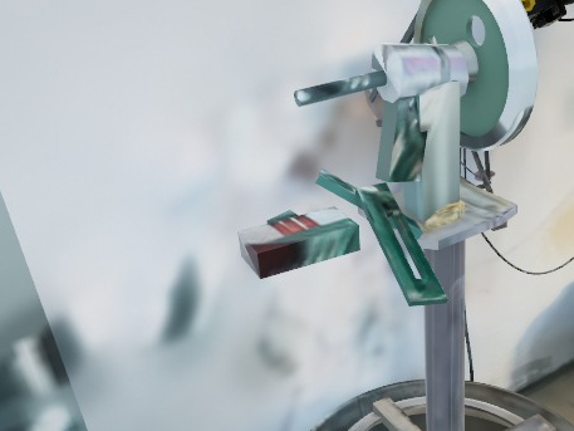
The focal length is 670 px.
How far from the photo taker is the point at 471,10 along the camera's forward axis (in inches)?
33.55

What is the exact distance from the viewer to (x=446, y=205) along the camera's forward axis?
3.077 feet

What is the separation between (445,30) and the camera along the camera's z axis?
3.011ft

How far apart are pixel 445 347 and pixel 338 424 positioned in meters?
0.502

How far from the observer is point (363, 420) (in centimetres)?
139.8

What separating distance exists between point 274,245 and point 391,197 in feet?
0.558

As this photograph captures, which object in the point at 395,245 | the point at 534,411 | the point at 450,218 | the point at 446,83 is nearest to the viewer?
the point at 395,245

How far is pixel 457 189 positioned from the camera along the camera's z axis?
3.066ft

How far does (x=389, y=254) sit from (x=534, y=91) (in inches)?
10.52

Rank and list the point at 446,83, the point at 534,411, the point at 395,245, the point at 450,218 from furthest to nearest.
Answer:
1. the point at 534,411
2. the point at 450,218
3. the point at 446,83
4. the point at 395,245

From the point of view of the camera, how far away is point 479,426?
1501 mm

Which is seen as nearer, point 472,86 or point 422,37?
point 472,86

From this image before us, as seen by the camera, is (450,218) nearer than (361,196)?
No

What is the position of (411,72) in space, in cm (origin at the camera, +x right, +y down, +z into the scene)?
(15.3, -17.4, 81.6)

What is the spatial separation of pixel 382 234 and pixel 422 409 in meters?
0.817

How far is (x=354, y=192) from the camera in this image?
2.895 ft

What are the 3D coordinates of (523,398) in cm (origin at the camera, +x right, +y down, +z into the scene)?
(51.6, 40.0, 143.6)

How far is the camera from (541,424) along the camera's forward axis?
1.283 metres

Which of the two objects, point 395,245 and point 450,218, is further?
point 450,218

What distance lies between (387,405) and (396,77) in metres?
0.808

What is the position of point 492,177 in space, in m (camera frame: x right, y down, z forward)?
(0.412, -0.075, 1.325)

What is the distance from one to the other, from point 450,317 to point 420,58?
415mm

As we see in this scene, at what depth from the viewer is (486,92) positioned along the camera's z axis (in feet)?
2.854
